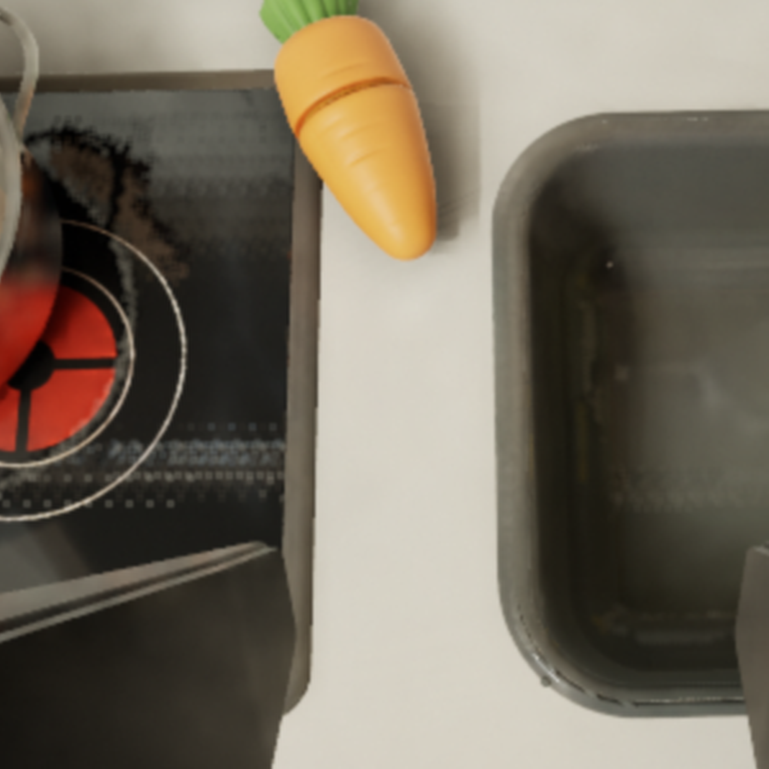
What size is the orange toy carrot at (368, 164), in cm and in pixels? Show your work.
Real size ≈ 4.8 cm
Endpoints: (351, 92), (392, 258)
Size in pixels = √((392 - 351)² + (258 - 92)²) = 171 px
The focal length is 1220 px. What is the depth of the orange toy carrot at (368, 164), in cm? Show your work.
Depth = focal length · real size / size in pixels = 1220 · 4.8 / 171 = 34.2 cm
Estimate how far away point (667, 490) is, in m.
0.411
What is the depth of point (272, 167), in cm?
37.3
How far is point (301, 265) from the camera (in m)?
0.364
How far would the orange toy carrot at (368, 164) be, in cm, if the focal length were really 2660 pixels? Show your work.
Depth = focal length · real size / size in pixels = 2660 · 4.8 / 171 = 74.7 cm
